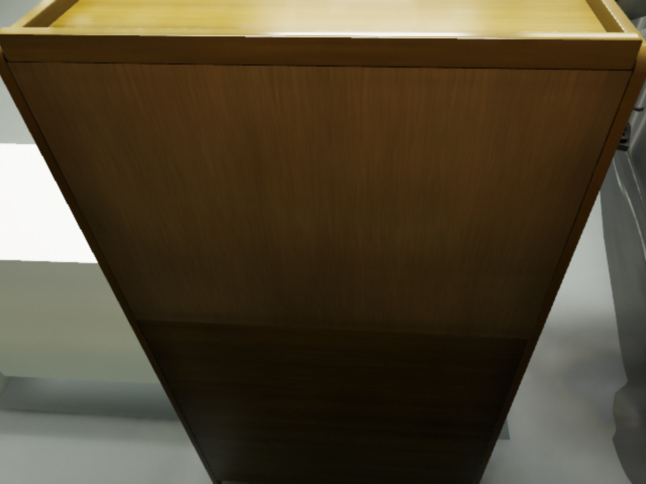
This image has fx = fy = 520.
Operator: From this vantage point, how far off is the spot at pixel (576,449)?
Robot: Roughly 122.7 centimeters
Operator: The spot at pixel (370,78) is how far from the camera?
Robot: Roughly 46.2 centimeters
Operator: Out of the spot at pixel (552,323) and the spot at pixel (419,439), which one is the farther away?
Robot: The spot at pixel (552,323)
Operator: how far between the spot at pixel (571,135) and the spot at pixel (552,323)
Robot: Roughly 114.7 centimeters
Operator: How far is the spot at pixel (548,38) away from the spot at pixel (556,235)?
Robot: Roughly 22.9 centimeters
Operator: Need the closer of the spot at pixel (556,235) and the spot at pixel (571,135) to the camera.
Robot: The spot at pixel (571,135)
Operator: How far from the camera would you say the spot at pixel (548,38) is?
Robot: Roughly 42.0 centimeters
